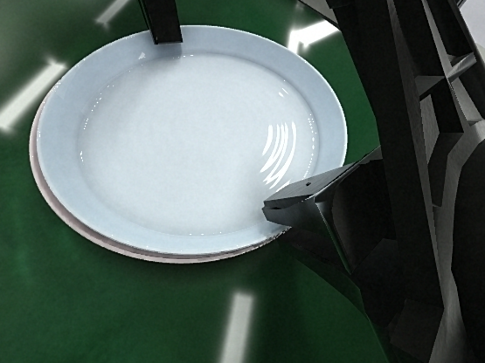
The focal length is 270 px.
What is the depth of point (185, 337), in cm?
13.6
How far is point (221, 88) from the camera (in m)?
0.20
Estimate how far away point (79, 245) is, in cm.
15.1
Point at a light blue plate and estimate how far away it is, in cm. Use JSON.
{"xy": [122, 113], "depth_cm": 18.0}
